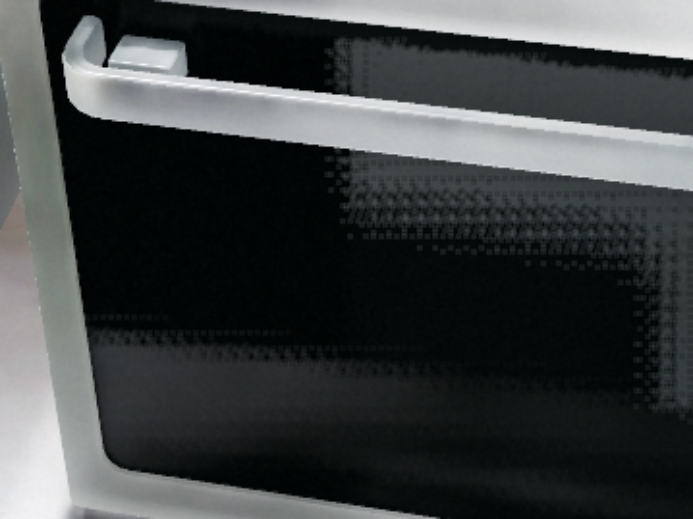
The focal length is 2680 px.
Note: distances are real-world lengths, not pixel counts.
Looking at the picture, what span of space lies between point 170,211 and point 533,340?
0.551 feet

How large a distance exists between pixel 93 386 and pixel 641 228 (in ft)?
0.947

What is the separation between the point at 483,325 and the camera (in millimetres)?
1164

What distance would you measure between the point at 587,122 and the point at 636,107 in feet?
0.072

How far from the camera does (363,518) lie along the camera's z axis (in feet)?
4.112

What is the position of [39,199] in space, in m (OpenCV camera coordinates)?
(-0.136, -0.026, 1.185)

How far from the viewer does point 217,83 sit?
1073 mm

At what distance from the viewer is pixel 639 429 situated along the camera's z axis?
3.860 feet

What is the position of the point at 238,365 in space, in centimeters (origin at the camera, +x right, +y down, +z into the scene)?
(-4.9, 4.8, 121.9)

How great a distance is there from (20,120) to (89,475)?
8.19 inches

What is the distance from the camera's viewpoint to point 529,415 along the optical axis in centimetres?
118.9

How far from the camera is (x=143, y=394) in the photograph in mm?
1247

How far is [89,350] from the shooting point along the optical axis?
123.8 cm

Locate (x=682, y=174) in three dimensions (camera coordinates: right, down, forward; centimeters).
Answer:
(12.9, -3.3, 103.3)

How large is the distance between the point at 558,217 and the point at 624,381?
0.090 m

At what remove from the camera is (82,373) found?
4.084 feet

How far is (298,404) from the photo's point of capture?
1.223 metres

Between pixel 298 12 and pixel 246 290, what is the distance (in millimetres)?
157
